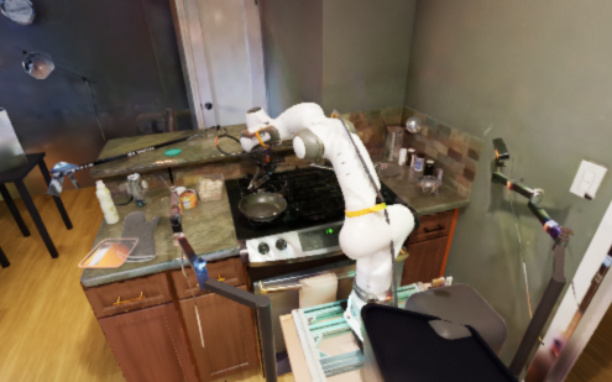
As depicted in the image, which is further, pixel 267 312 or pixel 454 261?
pixel 454 261

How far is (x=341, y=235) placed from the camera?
3.011ft

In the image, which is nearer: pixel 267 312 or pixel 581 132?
pixel 267 312

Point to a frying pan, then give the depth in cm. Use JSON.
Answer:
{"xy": [270, 203], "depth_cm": 147.4}

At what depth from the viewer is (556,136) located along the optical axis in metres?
1.161

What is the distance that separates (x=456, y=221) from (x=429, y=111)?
0.596m

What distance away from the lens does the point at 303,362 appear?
1.024 metres

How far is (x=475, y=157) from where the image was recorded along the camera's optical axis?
59.58 inches

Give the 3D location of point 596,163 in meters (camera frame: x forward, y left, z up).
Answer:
(1.058, -0.916, 0.086)

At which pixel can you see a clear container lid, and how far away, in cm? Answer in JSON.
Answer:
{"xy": [114, 252], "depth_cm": 126.0}

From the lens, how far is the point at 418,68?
70.92 inches

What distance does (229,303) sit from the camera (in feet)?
4.756

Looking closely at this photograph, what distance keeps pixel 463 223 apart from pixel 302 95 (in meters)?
1.224

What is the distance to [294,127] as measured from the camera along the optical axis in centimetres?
109.7

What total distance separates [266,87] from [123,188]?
191.4cm

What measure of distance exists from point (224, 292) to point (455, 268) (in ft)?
4.714

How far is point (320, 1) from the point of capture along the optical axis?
1.612 meters

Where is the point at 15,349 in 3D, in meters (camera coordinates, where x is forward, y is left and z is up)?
(1.952, 1.732, -0.942)

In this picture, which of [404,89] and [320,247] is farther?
[404,89]
